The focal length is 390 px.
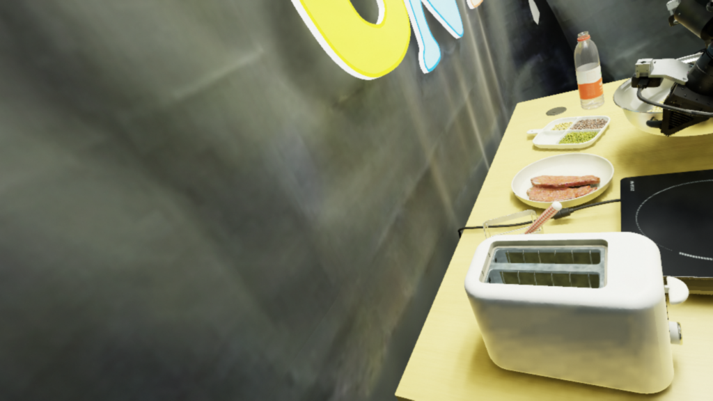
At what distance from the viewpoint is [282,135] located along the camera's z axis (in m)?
0.570

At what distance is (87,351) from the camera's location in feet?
1.096

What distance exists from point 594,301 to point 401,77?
23.34 inches

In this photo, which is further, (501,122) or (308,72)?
(501,122)

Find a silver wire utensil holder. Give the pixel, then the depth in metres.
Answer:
(518, 215), 0.728 metres

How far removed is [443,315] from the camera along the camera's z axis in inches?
28.69

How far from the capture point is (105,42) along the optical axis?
0.384 meters

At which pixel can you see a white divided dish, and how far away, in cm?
(549, 135), 113.0 cm

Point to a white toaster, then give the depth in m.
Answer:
[589,323], 0.453 m

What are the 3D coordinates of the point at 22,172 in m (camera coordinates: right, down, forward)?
(-0.276, -0.023, 0.320)

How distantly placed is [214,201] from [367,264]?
33.0 cm

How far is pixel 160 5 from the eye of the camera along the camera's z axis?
0.425 metres

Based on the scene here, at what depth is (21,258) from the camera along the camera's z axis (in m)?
0.306

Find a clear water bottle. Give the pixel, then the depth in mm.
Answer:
[591, 74], 1109 mm

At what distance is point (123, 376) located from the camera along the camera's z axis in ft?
1.173

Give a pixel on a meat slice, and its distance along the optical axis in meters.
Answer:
(591,179), 0.851 meters

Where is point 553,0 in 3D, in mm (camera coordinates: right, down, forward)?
(744, -757, 1464)

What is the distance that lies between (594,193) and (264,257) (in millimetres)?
686

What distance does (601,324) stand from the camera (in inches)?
17.56

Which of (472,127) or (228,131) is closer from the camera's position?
(228,131)

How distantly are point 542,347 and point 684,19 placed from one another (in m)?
0.553

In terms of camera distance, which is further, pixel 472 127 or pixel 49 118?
pixel 472 127

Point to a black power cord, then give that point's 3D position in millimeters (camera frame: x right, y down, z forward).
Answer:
(560, 215), at (420, 31, 796)
